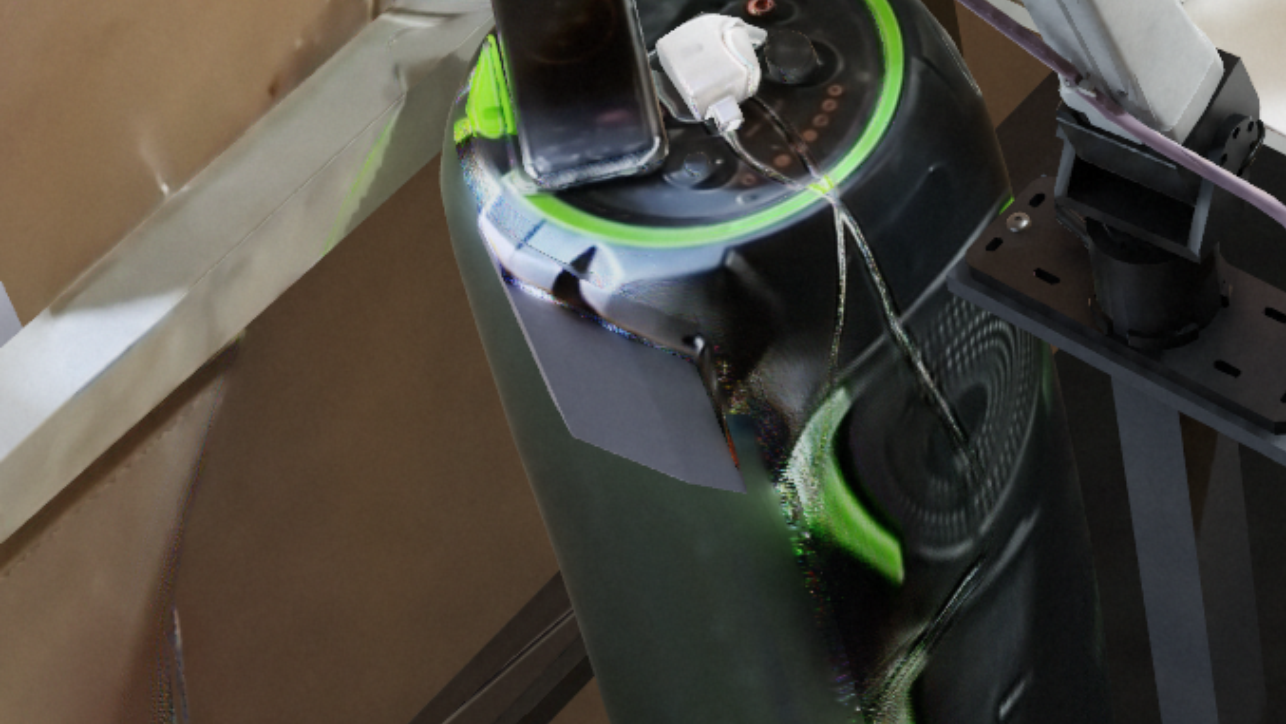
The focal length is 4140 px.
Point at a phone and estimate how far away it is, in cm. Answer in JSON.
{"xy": [568, 133], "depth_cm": 210.2}
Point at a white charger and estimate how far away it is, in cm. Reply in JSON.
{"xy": [728, 76], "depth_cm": 211.4}
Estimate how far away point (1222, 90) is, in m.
1.910
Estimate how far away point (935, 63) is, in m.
2.137
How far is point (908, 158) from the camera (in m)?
2.100
